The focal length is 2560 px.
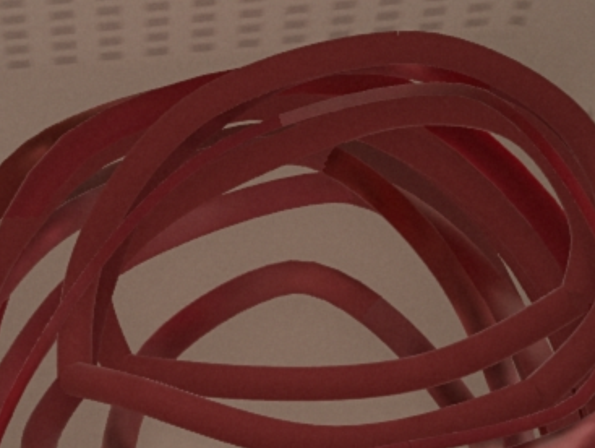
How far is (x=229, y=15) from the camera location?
0.498 metres

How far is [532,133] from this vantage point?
18.43 inches

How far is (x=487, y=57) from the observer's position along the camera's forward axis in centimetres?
48.2

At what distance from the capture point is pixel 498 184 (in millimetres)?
491

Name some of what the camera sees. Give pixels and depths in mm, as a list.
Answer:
- red cable coil (342, 86): 498 mm

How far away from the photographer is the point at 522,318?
0.466 m

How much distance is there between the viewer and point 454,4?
1.660 ft

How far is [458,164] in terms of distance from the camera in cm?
49.4

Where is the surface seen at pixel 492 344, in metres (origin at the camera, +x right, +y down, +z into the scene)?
(0.035, 0.022, 0.469)

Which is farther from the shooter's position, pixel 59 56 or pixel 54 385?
pixel 59 56

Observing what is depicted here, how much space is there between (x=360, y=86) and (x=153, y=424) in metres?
0.077

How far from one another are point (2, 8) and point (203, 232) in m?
0.060

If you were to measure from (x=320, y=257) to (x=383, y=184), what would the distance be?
0.020 metres

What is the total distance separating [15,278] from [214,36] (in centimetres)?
6.4

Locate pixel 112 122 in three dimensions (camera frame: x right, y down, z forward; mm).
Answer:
(-36, -20, 491)

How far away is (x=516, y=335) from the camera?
1.532 feet
